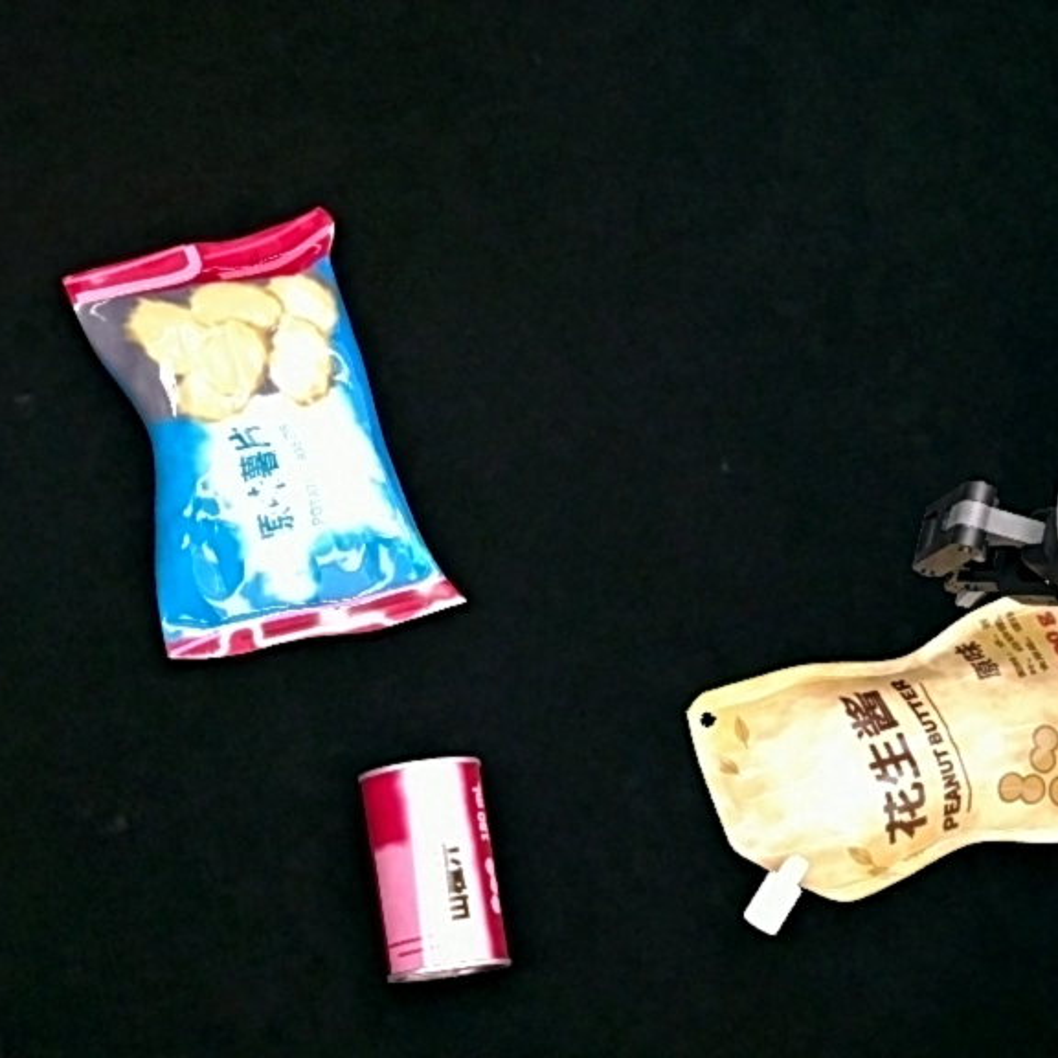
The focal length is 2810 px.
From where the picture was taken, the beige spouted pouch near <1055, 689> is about 1.2 meters away.
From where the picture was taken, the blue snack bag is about 1.2 meters away.
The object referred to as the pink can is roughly 0.1 meters long.
